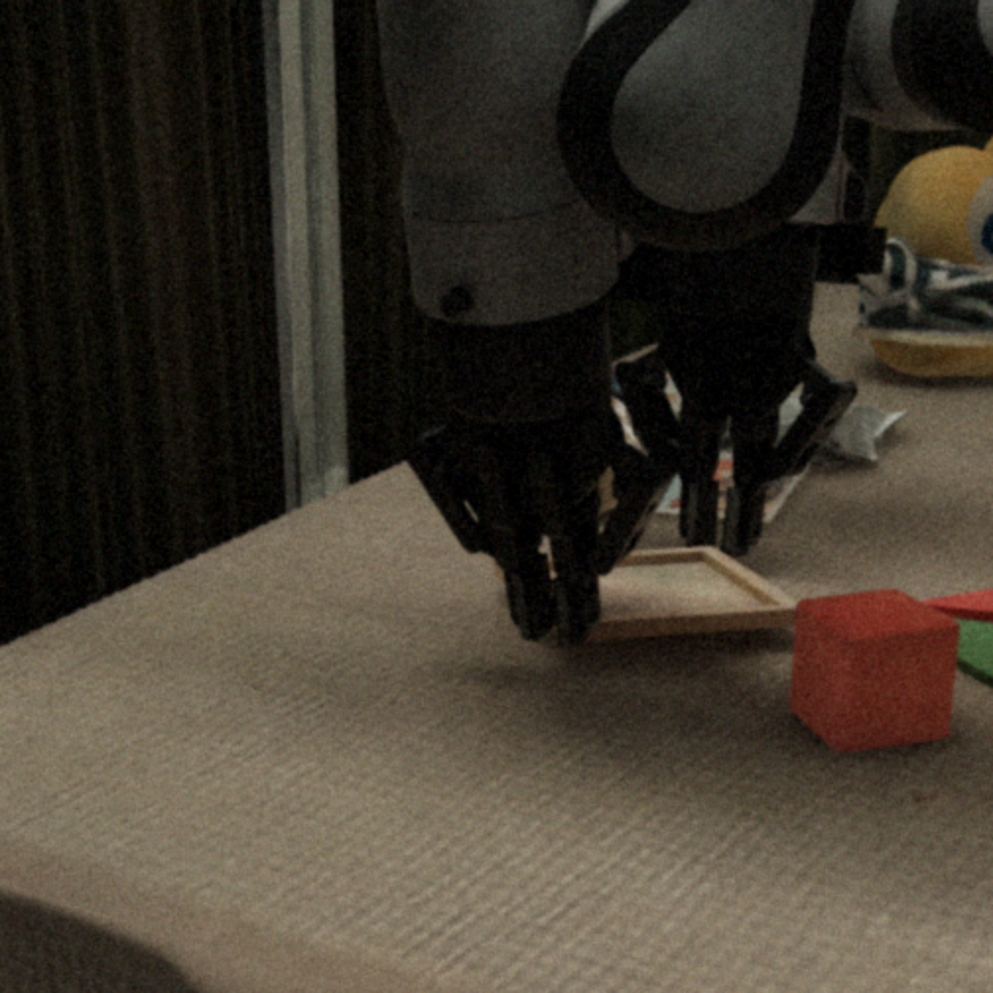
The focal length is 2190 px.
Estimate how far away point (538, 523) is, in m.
1.015
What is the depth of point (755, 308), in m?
1.109
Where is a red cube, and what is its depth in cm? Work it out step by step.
Location: (881, 666)
Endpoints: (792, 670), (955, 670)
Span in pixels = 955 - 792 = 163 px
Actual span ~ 7.1 cm
Depth = focal length * actual span / span in pixels = 2190 * 7.1 / 163 = 95.4 cm
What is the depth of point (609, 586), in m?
1.113
